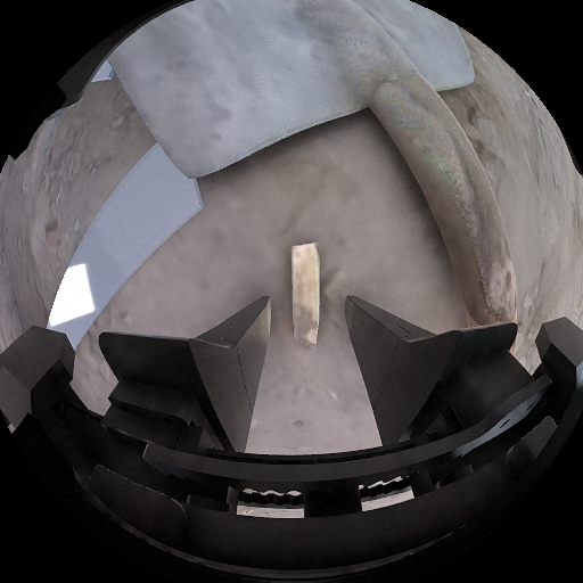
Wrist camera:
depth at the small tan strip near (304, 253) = 10.2 centimetres
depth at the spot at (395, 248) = 10.6 centimetres
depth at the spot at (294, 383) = 12.9 centimetres
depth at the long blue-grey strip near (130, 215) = 9.3 centimetres
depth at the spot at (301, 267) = 10.4 centimetres
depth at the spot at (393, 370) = 6.1 centimetres
